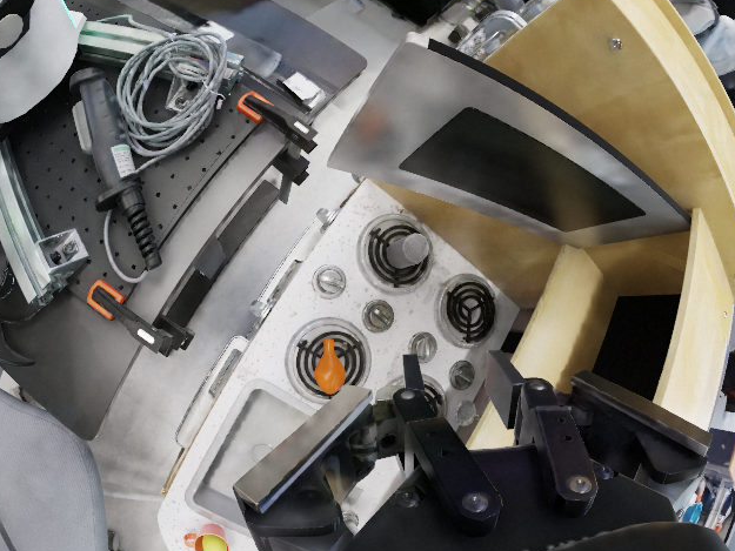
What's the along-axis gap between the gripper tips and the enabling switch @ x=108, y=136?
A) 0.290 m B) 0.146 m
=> B
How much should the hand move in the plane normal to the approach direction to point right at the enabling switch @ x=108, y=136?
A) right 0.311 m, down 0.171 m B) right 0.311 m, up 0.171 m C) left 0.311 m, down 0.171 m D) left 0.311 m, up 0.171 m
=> D
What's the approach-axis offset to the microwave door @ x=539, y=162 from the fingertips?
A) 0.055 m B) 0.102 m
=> B
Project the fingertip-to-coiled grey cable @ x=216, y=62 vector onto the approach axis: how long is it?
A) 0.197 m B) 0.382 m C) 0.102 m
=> A
